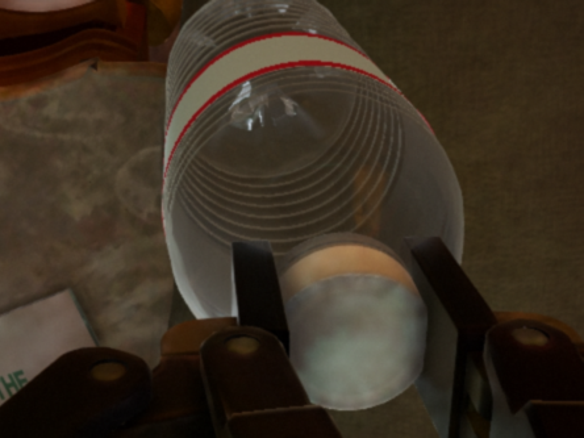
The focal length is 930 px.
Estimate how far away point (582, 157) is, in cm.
39.3
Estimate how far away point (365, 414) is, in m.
0.441
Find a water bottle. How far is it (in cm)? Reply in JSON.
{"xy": [275, 166], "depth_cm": 16.9}
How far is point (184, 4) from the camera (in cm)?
47.0
